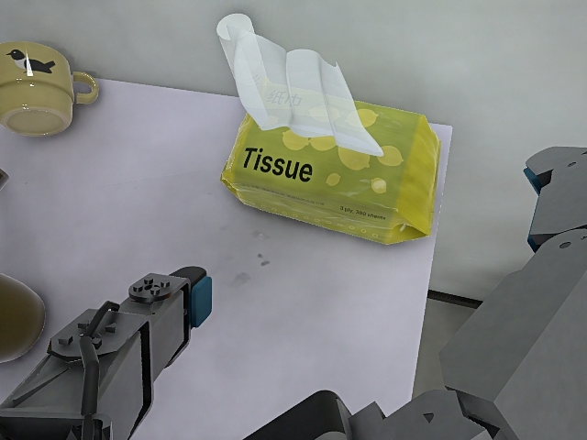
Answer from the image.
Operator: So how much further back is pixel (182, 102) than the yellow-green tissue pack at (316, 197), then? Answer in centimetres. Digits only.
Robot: 13.9
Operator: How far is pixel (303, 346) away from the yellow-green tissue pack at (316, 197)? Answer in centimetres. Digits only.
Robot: 13.1
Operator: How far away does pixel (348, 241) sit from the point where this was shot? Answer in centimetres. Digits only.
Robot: 39.8
